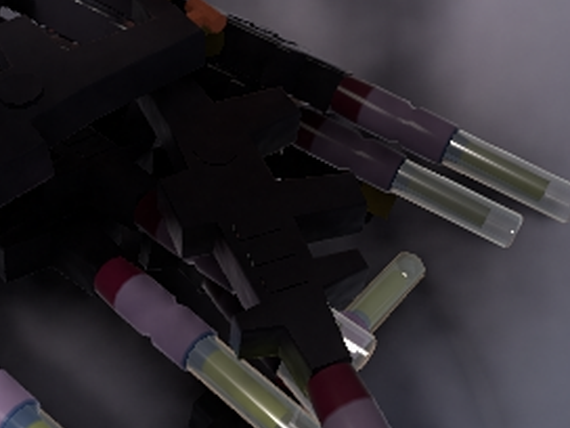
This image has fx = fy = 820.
### Identify the one closer to the camera: point (420,347) or point (189,229).
point (189,229)

### camera to point (302,145) distance pls
approximately 21.7 cm

### what depth is point (49,338) at
approximately 19.3 cm

### Where along the depth axis is point (168,418), counting from the camera?
approximately 18.4 cm

### Tell me how far it is between point (562,372) and point (49,338).
approximately 11.9 cm

### What distance separates point (562,372) from the camera?
approximately 18.9 cm

### How far off is point (520,72) from whoever took this picture?
approximately 21.6 cm

